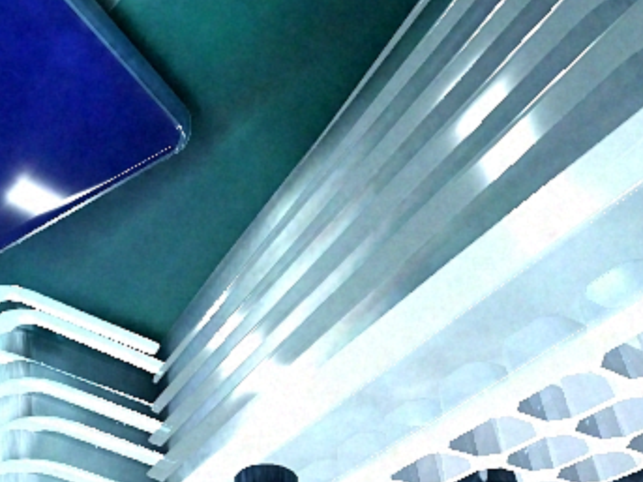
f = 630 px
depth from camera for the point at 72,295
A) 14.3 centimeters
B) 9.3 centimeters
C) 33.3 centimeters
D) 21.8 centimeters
D) 21.8 centimeters
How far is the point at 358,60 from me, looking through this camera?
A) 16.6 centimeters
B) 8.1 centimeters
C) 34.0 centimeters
A) 16.6 centimeters
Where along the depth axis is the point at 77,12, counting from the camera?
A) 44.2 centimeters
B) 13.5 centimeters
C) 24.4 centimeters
B) 13.5 centimeters
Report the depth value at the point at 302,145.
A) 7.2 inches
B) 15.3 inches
A) 7.2 inches
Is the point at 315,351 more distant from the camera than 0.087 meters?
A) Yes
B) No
A) Yes
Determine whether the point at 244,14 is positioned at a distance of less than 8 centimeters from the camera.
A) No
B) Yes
A) No
